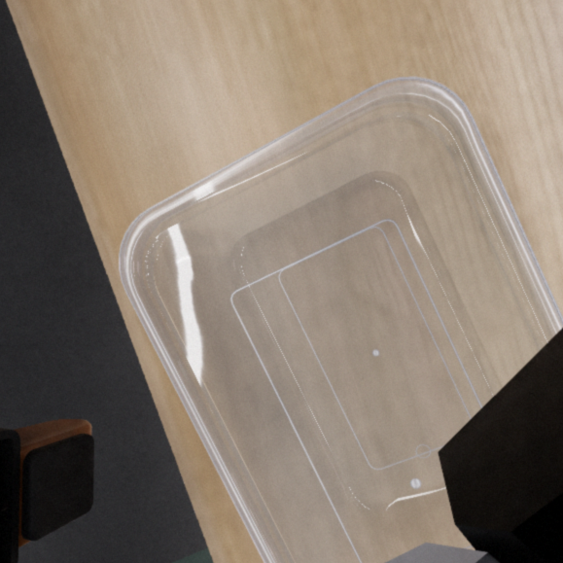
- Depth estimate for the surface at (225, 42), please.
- ~20.3 centimetres
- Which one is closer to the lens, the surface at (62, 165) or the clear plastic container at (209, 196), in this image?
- The clear plastic container at (209, 196)
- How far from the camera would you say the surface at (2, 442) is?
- ~11.9 centimetres
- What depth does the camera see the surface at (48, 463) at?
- ~12.3 centimetres
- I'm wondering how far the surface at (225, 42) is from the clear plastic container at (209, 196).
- ~8.9 centimetres
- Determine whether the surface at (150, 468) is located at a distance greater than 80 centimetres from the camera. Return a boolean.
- False
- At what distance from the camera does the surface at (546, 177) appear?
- ~19.0 centimetres
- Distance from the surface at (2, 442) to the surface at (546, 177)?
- ~20.0 centimetres
